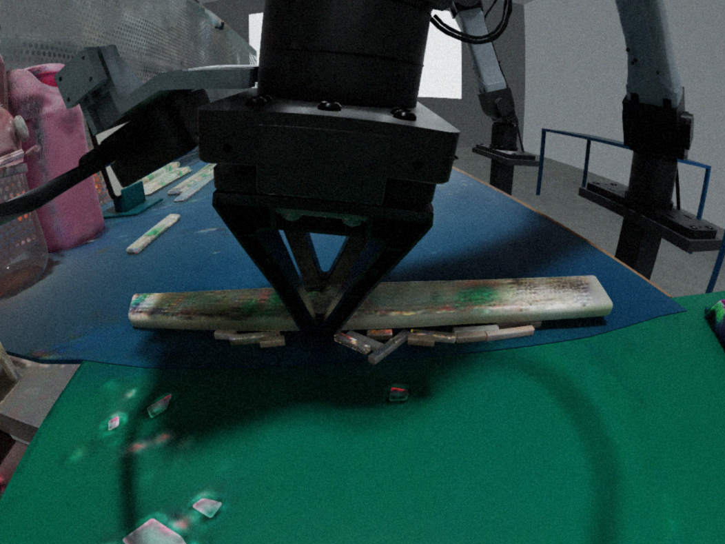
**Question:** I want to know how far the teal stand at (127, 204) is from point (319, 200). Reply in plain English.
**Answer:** Close to 15.9 inches.

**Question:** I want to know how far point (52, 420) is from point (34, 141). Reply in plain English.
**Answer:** Close to 11.5 inches.

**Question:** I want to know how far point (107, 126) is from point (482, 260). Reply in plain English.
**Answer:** Close to 8.9 inches.

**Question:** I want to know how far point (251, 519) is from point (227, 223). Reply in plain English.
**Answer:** Close to 3.5 inches.

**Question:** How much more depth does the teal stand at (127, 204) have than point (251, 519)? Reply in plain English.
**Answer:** About 11.5 inches further away.

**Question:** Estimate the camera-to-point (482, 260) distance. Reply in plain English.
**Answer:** Looks like 9.0 inches.

